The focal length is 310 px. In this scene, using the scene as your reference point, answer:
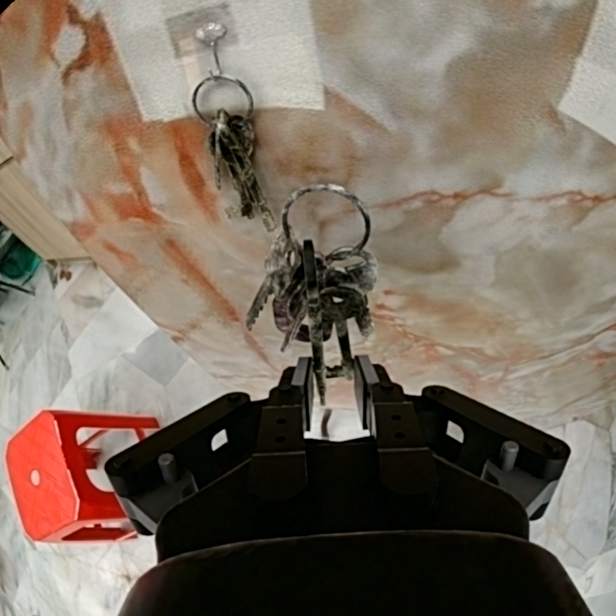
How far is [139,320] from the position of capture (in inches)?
44.51

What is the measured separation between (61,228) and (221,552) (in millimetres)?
1500

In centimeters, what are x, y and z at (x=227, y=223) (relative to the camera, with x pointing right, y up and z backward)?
(-5.8, 6.2, -21.8)

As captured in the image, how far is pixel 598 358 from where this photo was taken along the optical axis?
291mm

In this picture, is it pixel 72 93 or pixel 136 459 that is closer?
pixel 136 459

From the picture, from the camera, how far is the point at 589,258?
0.169m

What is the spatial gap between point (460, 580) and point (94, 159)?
10.24 inches

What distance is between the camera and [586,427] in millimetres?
722

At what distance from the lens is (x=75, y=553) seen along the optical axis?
72.0 centimetres

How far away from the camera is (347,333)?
0.137 m

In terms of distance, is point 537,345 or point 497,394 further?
point 497,394

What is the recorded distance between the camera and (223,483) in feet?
0.212

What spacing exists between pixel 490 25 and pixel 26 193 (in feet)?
4.670

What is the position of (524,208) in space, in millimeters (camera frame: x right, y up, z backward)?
(133, 65, -156)

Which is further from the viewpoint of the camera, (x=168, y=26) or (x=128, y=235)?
(x=128, y=235)

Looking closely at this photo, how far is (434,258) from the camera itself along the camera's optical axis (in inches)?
8.46

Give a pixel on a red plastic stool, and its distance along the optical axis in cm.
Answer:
[47, 504], 43.0 cm

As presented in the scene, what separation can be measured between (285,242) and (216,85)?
97mm
